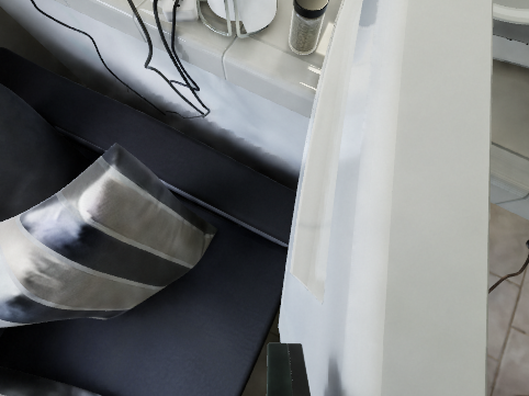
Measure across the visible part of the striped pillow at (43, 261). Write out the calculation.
Physical size ≈ 24.0 cm
Opposite edges: (14, 217), (81, 318)
Size in the image = sqrt((81 - 14)^2 + (318 - 217)^2) = 121 px
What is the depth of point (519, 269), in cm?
129.4
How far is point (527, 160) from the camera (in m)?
0.424
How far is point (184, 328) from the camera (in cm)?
81.1
